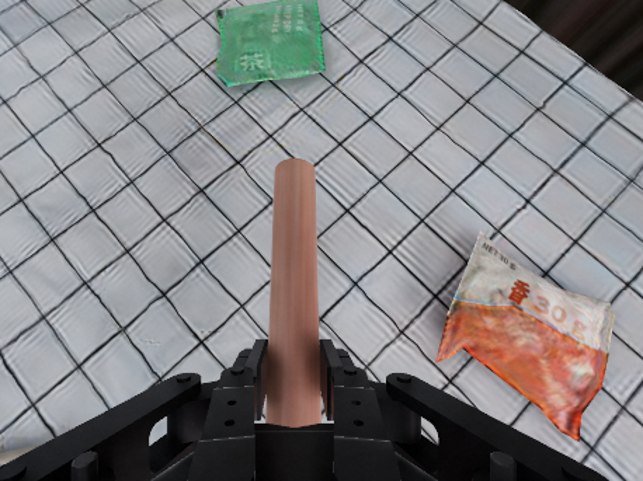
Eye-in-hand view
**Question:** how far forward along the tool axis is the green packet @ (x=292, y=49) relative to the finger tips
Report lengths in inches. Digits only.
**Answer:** 4.5

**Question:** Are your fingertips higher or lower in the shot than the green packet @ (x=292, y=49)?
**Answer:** lower

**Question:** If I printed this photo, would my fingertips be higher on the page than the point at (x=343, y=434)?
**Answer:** yes

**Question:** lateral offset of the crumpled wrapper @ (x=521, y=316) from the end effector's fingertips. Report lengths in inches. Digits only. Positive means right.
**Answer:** 5.8

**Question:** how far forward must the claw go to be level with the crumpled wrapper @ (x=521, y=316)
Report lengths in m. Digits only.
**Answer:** 0.041

